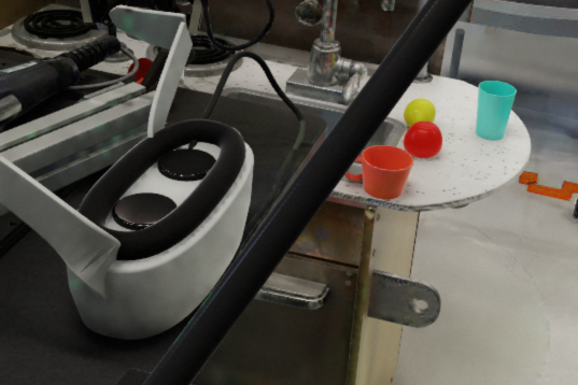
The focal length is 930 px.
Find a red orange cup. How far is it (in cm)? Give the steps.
Location: (382, 165)
Endpoints: (367, 192), (399, 148)
Size in pixels = sqrt((399 - 367)^2 + (192 - 148)^2) = 54 px
Physical size: about 6.5 cm
Distance from the camera = focal length * physical size / size in pixels = 930 * 6.5 / 54 = 111.9 cm
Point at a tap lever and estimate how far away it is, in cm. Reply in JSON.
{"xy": [352, 69], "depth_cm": 123.5}
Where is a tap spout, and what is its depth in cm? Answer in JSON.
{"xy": [326, 15], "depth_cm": 120.9}
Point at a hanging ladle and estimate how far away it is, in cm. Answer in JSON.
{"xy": [310, 17], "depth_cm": 131.1}
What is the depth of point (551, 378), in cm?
166.3
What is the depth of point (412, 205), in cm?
102.7
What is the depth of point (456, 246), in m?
2.012
